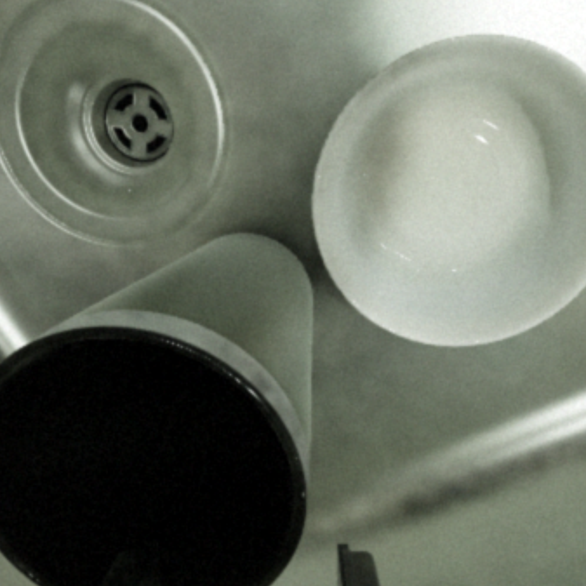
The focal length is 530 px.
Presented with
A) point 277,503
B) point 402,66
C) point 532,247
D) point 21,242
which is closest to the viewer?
point 277,503

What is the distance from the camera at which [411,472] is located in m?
0.30

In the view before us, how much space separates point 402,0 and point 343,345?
0.16 metres

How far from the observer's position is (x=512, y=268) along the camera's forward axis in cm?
24.9

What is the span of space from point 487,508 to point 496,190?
0.17 metres

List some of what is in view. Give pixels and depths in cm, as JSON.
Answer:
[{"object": "cup", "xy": [178, 381], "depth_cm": 24.1}, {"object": "white round dish", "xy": [517, 206], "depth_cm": 24.9}]

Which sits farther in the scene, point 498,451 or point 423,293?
point 498,451

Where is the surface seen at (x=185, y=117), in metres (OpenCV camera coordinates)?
(-0.057, -0.092, 0.290)

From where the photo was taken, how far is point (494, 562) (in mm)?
248

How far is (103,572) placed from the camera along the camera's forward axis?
15.0 cm

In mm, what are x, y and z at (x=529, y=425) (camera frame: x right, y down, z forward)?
(130, 73, 288)

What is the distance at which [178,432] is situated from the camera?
21.5 cm

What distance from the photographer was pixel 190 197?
0.27 m

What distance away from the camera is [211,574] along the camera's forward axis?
0.15 m

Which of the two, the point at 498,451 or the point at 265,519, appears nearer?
the point at 265,519

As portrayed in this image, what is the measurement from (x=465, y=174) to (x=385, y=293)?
6.5 cm

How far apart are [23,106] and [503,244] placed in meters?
0.24

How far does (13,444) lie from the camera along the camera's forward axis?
14.7 centimetres
